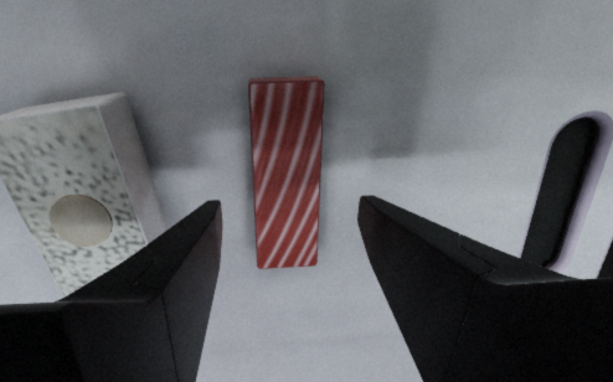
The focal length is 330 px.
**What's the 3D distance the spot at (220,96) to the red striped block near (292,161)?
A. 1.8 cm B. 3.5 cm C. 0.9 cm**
B. 3.5 cm

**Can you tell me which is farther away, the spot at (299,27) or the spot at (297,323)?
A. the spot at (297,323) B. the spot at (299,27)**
A. the spot at (297,323)

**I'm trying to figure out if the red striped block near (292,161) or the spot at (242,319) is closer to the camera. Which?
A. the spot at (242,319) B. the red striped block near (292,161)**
B. the red striped block near (292,161)

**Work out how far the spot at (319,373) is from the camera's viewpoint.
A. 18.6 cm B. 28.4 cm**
A. 18.6 cm

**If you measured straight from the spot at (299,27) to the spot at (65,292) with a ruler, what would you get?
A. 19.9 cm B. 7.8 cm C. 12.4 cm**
C. 12.4 cm

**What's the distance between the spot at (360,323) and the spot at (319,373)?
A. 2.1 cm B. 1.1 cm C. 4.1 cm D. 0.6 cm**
C. 4.1 cm

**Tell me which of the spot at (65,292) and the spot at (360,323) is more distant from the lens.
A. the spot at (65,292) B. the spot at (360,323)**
B. the spot at (360,323)

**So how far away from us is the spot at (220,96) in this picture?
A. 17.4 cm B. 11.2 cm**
B. 11.2 cm

